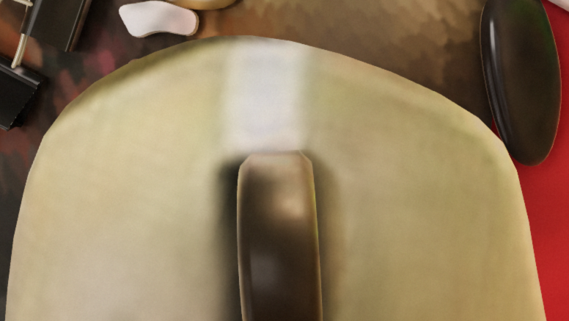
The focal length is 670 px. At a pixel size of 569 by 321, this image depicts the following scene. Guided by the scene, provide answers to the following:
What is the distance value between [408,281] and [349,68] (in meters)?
0.02

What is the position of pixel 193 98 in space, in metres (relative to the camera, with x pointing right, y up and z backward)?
(-0.009, 0.006, -0.069)

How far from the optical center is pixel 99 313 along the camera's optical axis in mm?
63

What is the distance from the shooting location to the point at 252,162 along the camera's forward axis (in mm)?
61

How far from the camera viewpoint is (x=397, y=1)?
0.21 m

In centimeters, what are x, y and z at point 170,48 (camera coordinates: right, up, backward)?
(-1.2, 1.2, -7.5)

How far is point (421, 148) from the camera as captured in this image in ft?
0.22

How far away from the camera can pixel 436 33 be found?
21.1 cm

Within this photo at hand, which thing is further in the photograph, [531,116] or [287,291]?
[531,116]

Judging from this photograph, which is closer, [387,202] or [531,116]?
[387,202]

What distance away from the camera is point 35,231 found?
68 mm

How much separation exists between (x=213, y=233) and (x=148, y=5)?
0.501 ft

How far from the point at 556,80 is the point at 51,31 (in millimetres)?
153

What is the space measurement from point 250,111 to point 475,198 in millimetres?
24

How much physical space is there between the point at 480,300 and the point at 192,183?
3.0cm

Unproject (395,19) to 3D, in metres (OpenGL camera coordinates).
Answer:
(0.035, 0.044, -0.211)

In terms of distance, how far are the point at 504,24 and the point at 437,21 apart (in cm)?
2.0

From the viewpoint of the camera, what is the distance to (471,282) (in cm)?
6.4

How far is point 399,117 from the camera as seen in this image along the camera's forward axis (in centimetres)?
6.9

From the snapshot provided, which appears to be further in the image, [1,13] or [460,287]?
[1,13]

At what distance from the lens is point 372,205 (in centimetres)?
6.5
